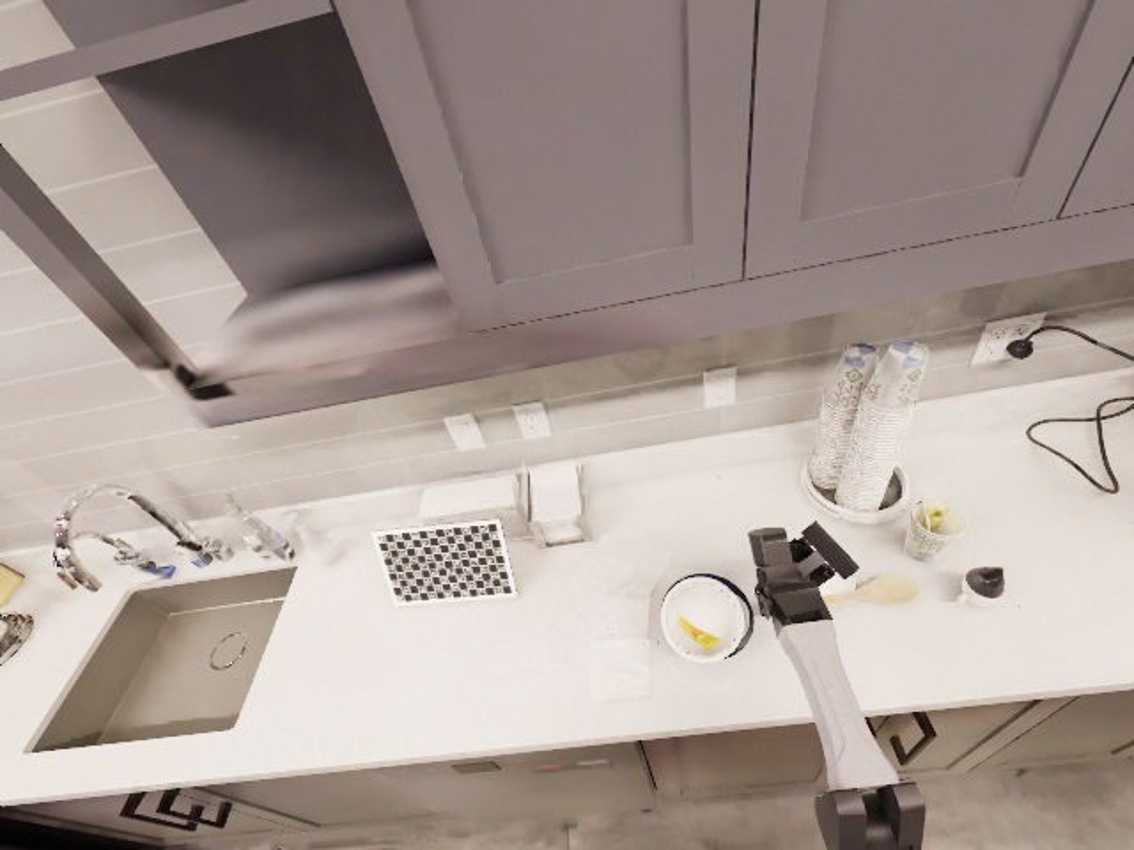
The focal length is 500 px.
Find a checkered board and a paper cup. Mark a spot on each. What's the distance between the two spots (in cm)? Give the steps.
Checkered board: at (481, 562), depth ≈ 114.0 cm
Paper cup: at (918, 551), depth ≈ 101.7 cm
Offset in the image plane ≈ 91.3 cm
Depth offset = 114.0 − 101.7 = 12.3 cm
Total distance = √(offset in the image plane² + depth offset²) = √(91.3² + 12.3²) = 92.1 cm
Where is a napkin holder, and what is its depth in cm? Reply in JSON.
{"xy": [587, 533], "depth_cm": 121.0}
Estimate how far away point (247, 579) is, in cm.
142.0
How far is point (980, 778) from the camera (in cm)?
142.0
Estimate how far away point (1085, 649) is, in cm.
87.9
